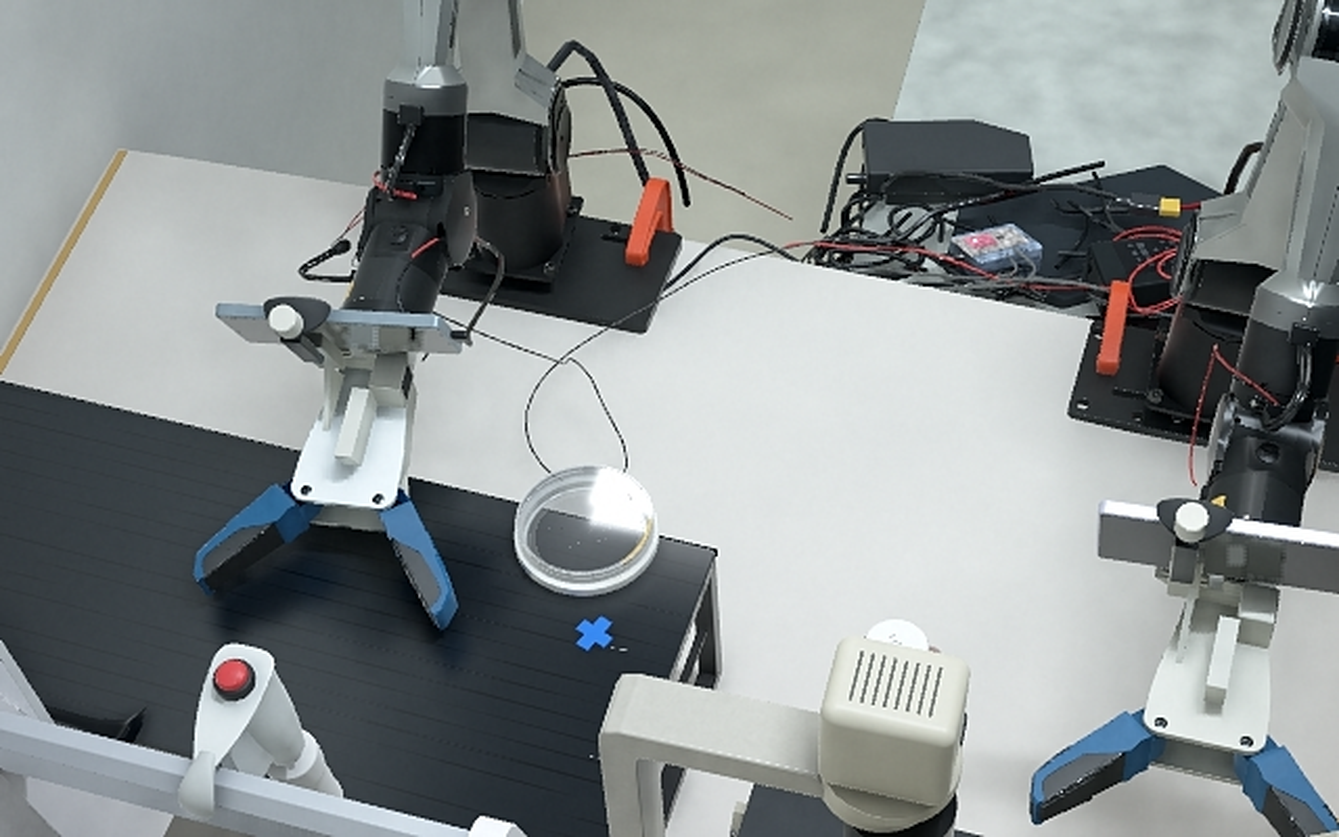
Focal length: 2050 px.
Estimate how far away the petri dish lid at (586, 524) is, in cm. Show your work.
Actual span ≈ 9.0 cm
Edges: (514, 524), (654, 524)
Apparent span = 654 - 514 = 140 px
Distance = focal length · actual span / apparent span = 2050 · 9.0 / 140 = 131.8 cm
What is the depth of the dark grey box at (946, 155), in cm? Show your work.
Actual span ≈ 14.6 cm
Edges: (864, 158), (1031, 153)
Apparent span = √((1031 - 864)² + (158 - 153)²) = 167 px
Distance = focal length · actual span / apparent span = 2050 · 14.6 / 167 = 179.2 cm
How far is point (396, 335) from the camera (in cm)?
127.1
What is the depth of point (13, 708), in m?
1.00
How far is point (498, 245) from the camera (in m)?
1.64
